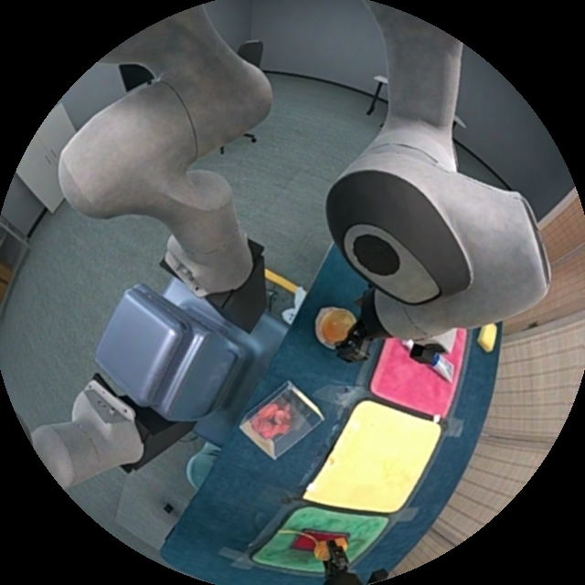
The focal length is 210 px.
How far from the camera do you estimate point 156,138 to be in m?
0.109

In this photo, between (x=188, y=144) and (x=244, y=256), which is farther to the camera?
(x=244, y=256)

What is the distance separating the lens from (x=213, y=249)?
301mm

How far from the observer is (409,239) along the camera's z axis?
0.304ft

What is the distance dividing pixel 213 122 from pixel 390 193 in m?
0.169

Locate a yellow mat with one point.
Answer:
[380, 473]

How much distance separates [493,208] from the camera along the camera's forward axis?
0.229 feet

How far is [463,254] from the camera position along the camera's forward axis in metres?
0.089

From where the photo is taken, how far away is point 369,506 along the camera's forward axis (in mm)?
285

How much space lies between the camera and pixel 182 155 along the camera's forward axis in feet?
0.470

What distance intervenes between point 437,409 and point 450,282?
0.502m

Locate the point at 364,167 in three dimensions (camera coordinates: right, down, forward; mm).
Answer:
(41, -71, 99)

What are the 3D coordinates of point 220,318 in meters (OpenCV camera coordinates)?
(-0.307, 0.111, 0.851)

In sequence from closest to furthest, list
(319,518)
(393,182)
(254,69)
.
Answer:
(393,182)
(254,69)
(319,518)

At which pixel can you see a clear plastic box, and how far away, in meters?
[271,420], 0.287 meters

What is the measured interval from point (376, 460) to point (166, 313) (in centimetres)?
57.1

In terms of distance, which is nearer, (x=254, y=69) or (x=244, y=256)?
(x=254, y=69)

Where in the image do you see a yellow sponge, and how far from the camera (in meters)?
(486, 332), 0.439 meters

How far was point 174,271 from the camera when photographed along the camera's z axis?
1.407 ft

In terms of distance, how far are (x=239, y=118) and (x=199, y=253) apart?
0.208 meters
